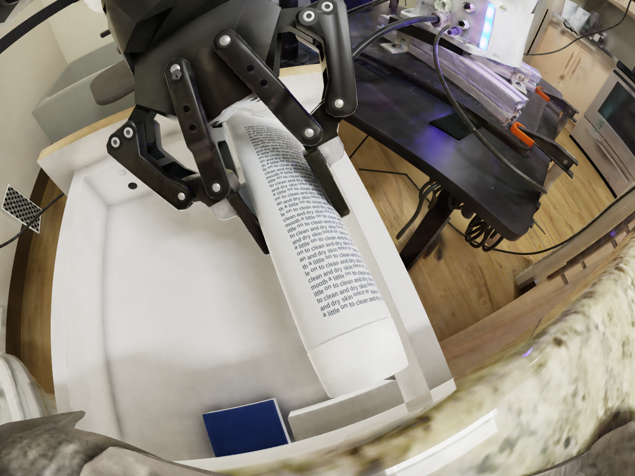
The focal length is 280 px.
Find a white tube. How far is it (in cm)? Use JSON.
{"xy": [316, 296], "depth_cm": 10.2}
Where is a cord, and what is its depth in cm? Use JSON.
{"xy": [485, 142], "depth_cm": 24.1}
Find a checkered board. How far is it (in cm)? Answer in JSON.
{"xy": [24, 214], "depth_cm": 89.0}
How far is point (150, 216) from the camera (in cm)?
22.6
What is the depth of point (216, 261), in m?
0.208
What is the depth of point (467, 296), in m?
0.944
